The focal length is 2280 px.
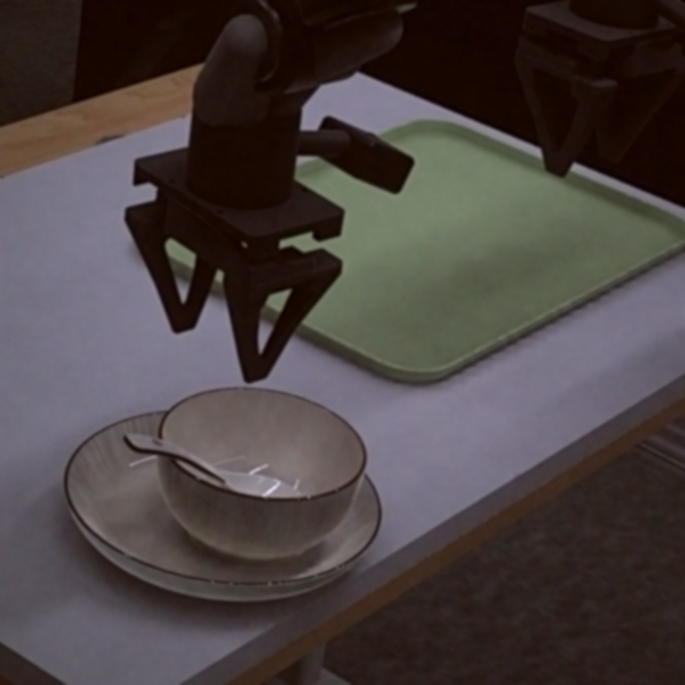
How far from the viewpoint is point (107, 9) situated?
9.891ft

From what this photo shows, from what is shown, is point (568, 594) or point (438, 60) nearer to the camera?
point (568, 594)

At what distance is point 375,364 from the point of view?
1490mm

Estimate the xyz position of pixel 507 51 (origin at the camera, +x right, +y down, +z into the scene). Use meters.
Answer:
(0.211, -0.374, 2.930)

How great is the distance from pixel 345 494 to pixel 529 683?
1.068 meters

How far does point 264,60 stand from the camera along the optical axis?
1.100 m

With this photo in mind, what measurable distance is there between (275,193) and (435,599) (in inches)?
49.33

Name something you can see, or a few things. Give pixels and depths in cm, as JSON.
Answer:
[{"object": "white ceramic spoon", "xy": [176, 453], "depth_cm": 122.0}]

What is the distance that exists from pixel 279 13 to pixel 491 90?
1.892 m

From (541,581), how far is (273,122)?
1344mm

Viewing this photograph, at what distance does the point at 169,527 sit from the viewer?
1282 millimetres

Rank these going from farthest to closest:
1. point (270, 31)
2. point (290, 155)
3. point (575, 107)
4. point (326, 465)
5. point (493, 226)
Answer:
point (575, 107) > point (493, 226) > point (326, 465) > point (290, 155) > point (270, 31)

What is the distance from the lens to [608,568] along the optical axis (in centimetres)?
245.8

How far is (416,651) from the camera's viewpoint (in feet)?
7.474

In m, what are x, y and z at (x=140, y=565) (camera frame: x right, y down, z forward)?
(-0.107, 0.118, 1.213)

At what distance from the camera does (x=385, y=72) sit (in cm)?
306.6

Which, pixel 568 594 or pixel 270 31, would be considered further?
pixel 568 594

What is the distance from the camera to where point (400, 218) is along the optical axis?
1709 mm
